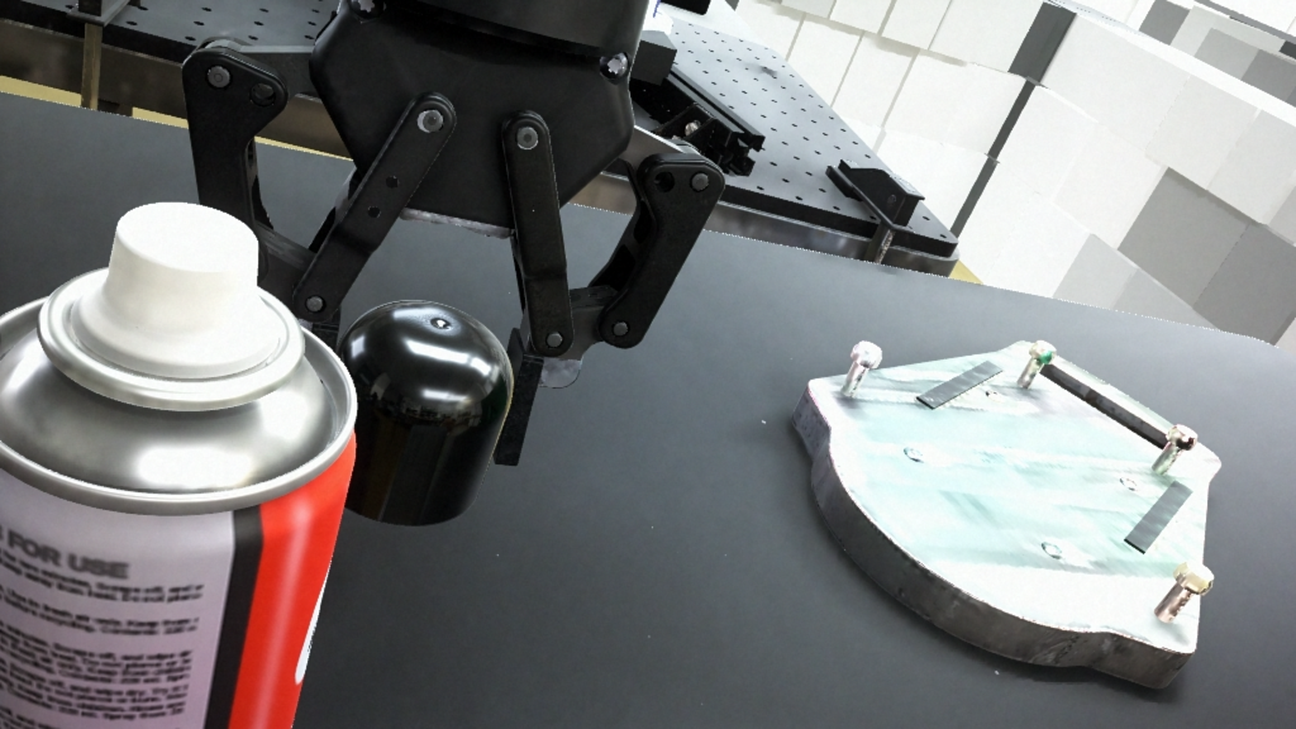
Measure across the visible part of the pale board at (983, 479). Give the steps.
True span ~ 18.6 cm
Edges: (816, 378), (1199, 610)
Apparent span = sqrt((1199 - 816)**2 + (610 - 378)**2) = 448 px
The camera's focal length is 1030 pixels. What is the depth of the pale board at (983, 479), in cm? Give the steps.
Depth = focal length * true span / apparent span = 1030 * 18.6 / 448 = 42.8 cm
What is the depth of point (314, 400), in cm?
14.7
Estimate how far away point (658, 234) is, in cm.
28.5
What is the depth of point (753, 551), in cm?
39.2
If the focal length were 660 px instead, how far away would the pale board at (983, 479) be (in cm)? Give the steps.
Depth = focal length * true span / apparent span = 660 * 18.6 / 448 = 27.4 cm
